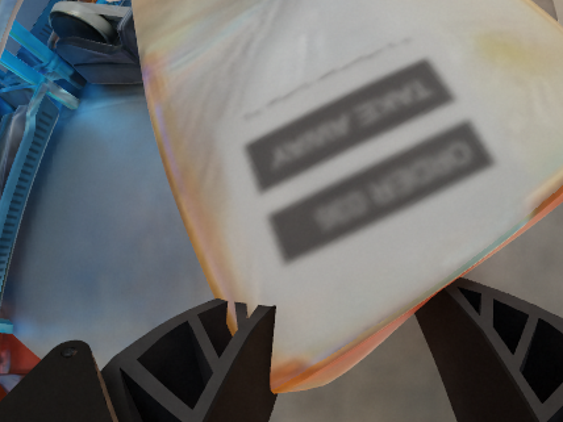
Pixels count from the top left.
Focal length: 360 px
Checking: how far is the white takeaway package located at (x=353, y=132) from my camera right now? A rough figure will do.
Approx. 8 centimeters.
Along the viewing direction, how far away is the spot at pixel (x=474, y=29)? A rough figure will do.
Approx. 7 centimeters.
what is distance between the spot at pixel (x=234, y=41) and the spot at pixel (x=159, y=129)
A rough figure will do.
Approx. 3 centimeters.
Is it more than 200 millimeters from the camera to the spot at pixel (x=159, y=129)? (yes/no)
No.
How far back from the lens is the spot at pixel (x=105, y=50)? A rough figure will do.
Approx. 31 centimeters.
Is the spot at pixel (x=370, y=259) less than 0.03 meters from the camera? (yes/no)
No.
